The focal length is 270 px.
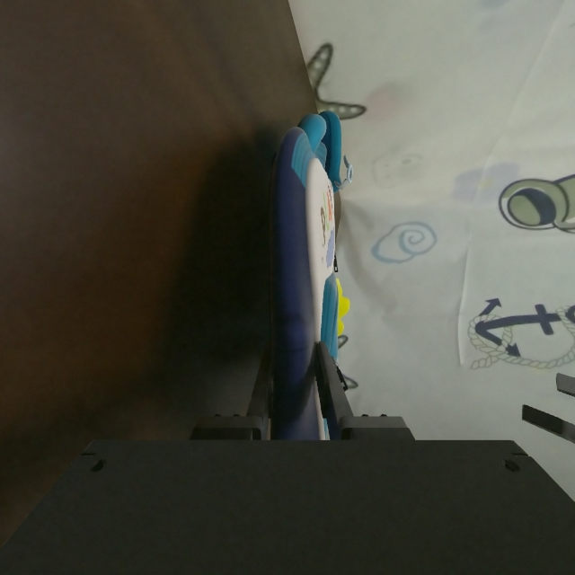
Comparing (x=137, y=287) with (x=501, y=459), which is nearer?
(x=501, y=459)

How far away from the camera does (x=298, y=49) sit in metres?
0.34

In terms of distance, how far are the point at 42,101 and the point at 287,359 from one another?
0.529 feet

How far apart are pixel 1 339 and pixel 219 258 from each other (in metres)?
0.15

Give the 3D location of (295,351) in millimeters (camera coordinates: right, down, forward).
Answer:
(4, 35, 146)

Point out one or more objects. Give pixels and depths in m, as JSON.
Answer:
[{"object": "blue backpack", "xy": [294, 278], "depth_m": 0.159}]

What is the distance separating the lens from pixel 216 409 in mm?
268

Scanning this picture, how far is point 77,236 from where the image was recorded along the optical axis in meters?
0.13

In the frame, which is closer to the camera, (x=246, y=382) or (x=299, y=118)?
(x=246, y=382)

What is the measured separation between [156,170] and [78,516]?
0.17m

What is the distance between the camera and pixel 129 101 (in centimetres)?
15.0

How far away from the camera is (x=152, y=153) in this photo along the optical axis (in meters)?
0.17

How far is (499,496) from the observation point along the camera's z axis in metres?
0.08

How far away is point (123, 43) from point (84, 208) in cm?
9.1

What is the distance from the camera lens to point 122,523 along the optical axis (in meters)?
0.07

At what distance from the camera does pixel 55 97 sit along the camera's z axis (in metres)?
0.12

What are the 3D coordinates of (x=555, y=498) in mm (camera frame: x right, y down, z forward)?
(79, 62, 79)

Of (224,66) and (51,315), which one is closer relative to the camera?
(51,315)
